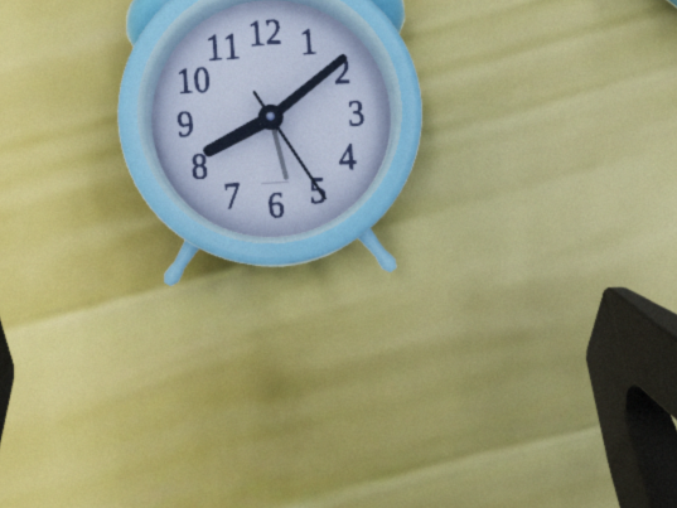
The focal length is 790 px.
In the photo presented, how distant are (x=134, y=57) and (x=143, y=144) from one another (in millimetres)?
25

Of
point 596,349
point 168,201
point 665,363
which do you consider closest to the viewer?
point 665,363

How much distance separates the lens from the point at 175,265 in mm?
223

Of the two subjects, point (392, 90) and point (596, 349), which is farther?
point (392, 90)

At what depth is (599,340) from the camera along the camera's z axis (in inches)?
4.66

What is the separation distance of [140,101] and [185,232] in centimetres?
3.9

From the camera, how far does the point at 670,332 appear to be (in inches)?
3.82

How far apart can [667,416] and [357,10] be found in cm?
15.0

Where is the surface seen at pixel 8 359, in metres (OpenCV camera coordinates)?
(-0.050, 0.016, 0.118)

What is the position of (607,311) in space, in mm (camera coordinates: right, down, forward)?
(39, 8, 115)

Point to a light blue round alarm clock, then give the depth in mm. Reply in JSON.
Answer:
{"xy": [216, 134], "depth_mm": 221}

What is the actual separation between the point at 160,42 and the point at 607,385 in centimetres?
15.7

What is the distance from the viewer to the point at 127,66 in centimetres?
21.9

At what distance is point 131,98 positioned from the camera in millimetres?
218

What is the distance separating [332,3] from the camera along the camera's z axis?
223 mm

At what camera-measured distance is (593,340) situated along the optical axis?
0.396ft

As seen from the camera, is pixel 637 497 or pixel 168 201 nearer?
pixel 637 497

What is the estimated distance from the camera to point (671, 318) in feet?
0.334
